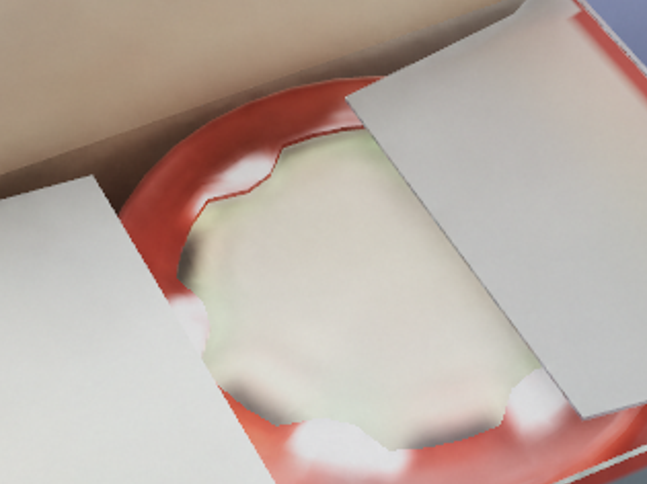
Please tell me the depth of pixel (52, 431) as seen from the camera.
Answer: Around 5.8 inches.
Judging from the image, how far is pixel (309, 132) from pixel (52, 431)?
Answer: Roughly 1.6 inches in a straight line.
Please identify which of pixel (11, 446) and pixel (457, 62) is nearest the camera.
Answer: Pixel (11, 446) is in front.
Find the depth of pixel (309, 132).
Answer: I'd estimate 6.7 inches.
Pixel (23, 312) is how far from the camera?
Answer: About 6.2 inches from the camera.
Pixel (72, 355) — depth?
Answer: 6.0 inches.
